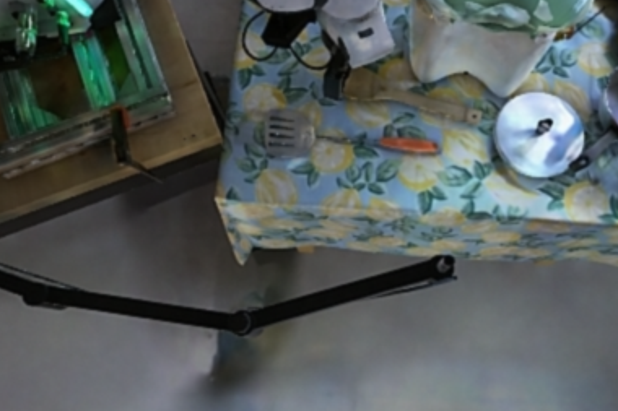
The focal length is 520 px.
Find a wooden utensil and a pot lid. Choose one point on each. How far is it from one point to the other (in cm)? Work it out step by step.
Wooden utensil: pixel (358, 86), depth ≈ 90.8 cm
Pot lid: pixel (544, 148), depth ≈ 86.6 cm
Difference in the image plane ≈ 33.3 cm
Depth difference = 90.8 - 86.6 = 4.2 cm
Total distance = sqrt(difference in the image plane^2 + depth difference^2) = sqrt(33.3^2 + 4.2^2) = 33.6 cm
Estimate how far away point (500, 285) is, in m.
1.597
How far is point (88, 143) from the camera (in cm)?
79.3
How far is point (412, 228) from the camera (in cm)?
94.5
